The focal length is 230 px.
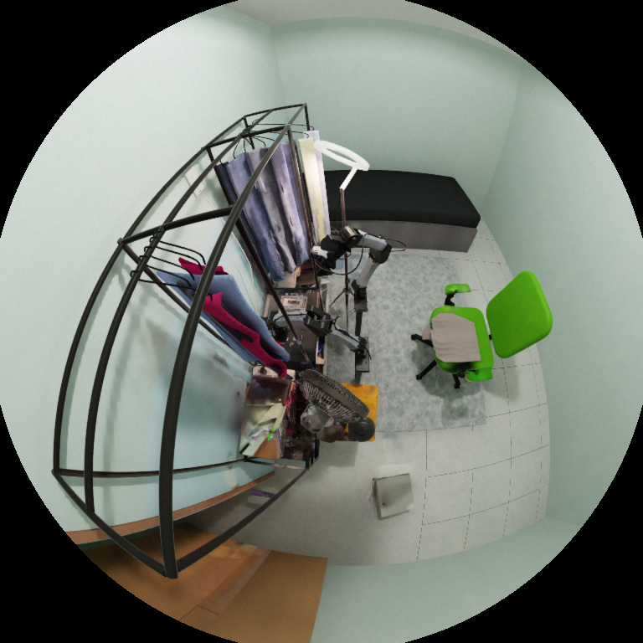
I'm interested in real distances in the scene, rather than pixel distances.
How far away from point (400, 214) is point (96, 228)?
2.371 meters

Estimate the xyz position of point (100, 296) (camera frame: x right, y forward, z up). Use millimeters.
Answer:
(-542, 370, 60)

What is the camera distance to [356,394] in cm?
132.1

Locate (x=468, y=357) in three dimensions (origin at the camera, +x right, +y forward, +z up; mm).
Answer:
(1021, 1351, -253)

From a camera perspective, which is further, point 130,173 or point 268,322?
point 268,322

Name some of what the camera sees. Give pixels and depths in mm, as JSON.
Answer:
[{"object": "green office chair", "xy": [452, 339], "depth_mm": 1422}, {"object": "stand", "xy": [362, 163], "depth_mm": 761}, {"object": "hanging pale yellow garment", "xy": [309, 146], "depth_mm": 765}, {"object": "hanging blue clothes", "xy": [254, 215], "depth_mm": 982}, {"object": "black desk fan", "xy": [333, 424], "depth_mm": 1208}]

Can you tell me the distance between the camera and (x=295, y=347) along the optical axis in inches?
52.52

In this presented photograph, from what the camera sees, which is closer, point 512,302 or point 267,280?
point 267,280

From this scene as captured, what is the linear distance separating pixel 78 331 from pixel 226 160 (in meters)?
1.042

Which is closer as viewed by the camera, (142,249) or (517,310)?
(142,249)

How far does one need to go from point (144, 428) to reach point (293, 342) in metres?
0.958

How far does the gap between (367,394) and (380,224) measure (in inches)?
68.72

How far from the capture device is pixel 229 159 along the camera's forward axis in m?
0.920

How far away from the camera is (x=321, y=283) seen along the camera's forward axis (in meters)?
2.006

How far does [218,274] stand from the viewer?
43.0 cm

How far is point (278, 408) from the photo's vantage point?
0.981m

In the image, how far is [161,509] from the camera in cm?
13.9

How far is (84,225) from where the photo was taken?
0.291 m
